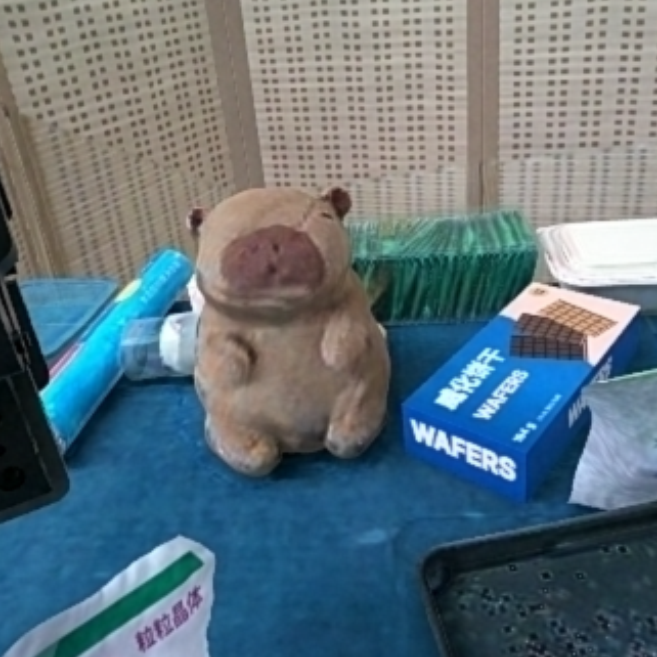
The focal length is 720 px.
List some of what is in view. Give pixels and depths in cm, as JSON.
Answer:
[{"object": "brown capybara figurine", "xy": [320, 351], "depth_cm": 49.8}]

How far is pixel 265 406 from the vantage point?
49.8cm

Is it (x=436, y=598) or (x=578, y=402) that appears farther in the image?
(x=578, y=402)

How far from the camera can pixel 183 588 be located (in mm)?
305

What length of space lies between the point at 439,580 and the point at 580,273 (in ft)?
1.05

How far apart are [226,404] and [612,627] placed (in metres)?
0.28

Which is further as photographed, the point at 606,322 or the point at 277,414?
the point at 606,322

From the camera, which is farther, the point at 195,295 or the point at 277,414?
the point at 195,295

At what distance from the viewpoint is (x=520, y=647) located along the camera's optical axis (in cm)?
38.2

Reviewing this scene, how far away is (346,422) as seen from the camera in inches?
20.03

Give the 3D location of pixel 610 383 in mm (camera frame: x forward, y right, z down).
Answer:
(373, 150, 29)

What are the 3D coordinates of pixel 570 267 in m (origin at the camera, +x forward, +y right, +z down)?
(0.633, 0.218, -0.056)

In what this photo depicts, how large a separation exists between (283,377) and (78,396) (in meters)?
0.18

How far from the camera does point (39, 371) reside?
0.804ft

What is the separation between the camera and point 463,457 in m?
0.49

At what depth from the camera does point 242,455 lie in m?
0.50

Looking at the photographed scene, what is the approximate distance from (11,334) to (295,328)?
347 mm

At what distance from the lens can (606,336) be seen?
54.9cm
